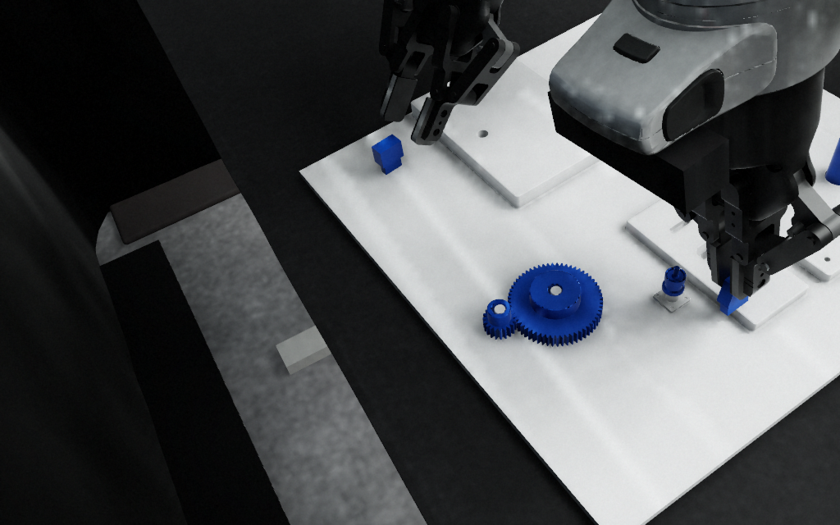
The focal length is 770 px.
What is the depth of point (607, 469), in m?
0.446
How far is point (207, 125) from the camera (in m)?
0.711
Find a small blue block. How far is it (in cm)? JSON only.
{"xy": [385, 152], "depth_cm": 60.9}
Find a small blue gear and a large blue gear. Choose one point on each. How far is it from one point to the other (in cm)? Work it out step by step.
Small blue gear: at (499, 327), depth ≈ 50.6 cm
Large blue gear: at (546, 318), depth ≈ 50.6 cm
Gap in the image plane ≈ 3.2 cm
Depth gap = 50.6 - 50.6 = 0.0 cm
Straight-line distance = √(gap in the image plane² + depth gap²) = √(3.2² + 0.0²) = 3.2 cm
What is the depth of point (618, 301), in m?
0.520
